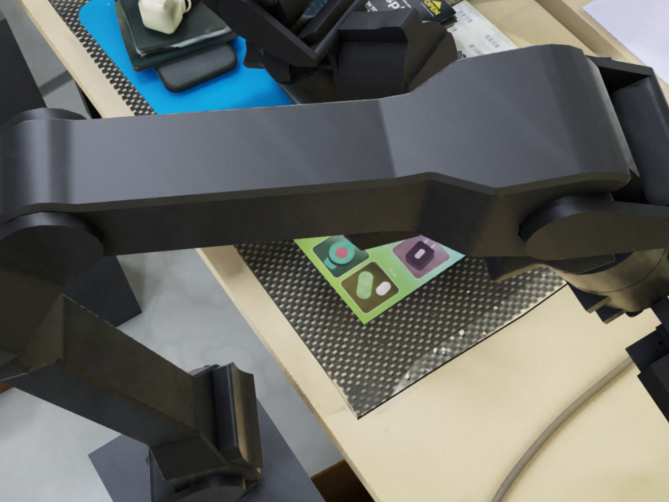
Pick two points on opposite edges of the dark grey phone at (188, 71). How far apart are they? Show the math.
Actual size ≈ 8.1 cm
Edges: (161, 81), (236, 55)
Apparent size = √((236 − 161)² + (81 − 55)²) = 79 px
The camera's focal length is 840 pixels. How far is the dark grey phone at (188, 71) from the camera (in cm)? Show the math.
Depth = focal length × actual size ÷ apparent size = 840 × 8.1 ÷ 79 = 86.1 cm
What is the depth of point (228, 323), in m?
1.56
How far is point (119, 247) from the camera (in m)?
0.30
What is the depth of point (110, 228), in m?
0.29
